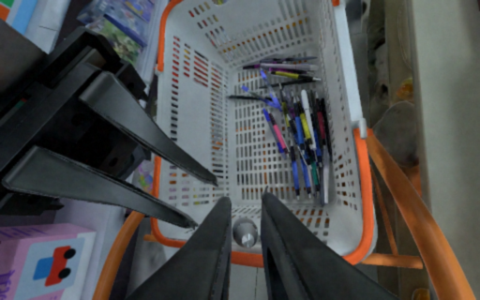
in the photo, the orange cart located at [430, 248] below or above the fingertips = below
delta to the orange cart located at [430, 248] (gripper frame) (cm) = 16 right; 10 down; 6 forward
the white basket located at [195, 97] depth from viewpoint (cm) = 48
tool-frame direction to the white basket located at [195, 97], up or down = down
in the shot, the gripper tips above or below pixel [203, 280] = above
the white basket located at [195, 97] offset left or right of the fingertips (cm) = 11 left
